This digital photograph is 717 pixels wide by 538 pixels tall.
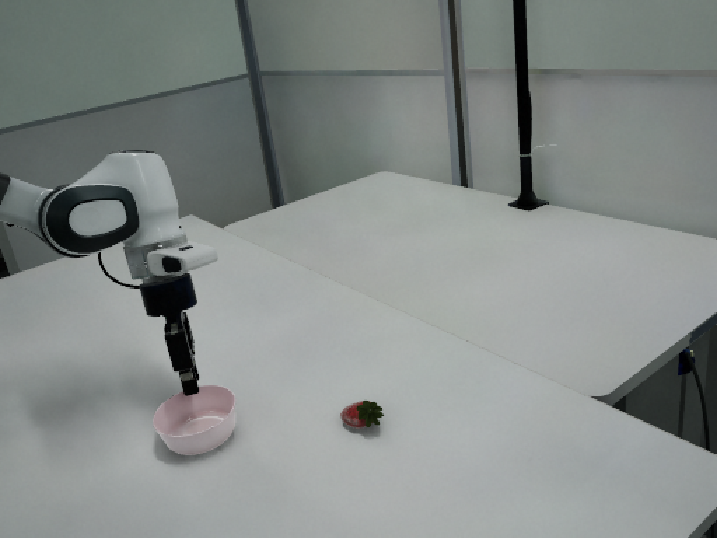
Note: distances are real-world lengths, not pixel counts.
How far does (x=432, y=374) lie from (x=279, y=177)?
1788 mm

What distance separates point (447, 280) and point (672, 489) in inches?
25.03

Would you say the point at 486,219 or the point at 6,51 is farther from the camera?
the point at 6,51

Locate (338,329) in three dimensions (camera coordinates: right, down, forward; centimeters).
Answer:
(-3.7, 11.1, 117.2)

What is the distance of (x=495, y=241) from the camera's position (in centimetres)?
143.8

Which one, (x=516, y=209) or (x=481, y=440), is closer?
(x=481, y=440)

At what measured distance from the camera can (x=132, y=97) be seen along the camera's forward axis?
223.5 centimetres

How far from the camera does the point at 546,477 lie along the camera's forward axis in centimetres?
77.0

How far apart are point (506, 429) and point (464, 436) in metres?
0.06

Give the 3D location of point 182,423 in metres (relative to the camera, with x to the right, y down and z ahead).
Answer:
(-0.265, 0.233, 0.969)

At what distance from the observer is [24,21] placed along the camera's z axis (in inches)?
78.57

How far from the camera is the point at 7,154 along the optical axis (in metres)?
2.06

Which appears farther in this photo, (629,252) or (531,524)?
(629,252)

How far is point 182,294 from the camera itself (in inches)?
36.43

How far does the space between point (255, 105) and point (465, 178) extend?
102.9 cm

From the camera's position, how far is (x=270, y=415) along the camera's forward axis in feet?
3.16

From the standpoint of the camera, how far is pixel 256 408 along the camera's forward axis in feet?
3.23
